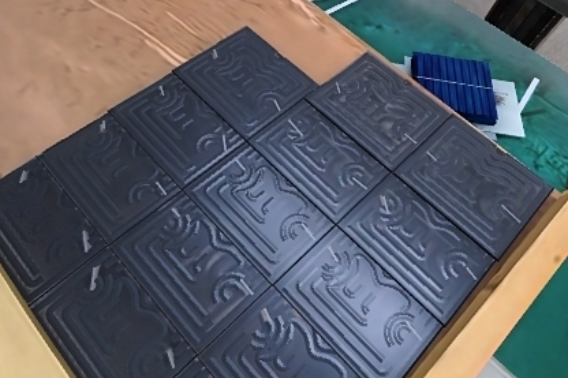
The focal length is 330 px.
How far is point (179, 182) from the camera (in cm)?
20.2
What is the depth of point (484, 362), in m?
0.161
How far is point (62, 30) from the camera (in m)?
0.250
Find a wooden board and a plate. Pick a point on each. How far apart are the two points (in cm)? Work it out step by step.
Wooden board: at (44, 56), depth ≈ 24.1 cm
Plate: at (352, 296), depth ≈ 18.2 cm
Difference across the image ≈ 26.5 cm
Depth difference = 24.1 - 18.2 = 5.9 cm
Distance = √(difference across the image² + depth difference²) = √(26.5² + 5.9²) = 27.1 cm
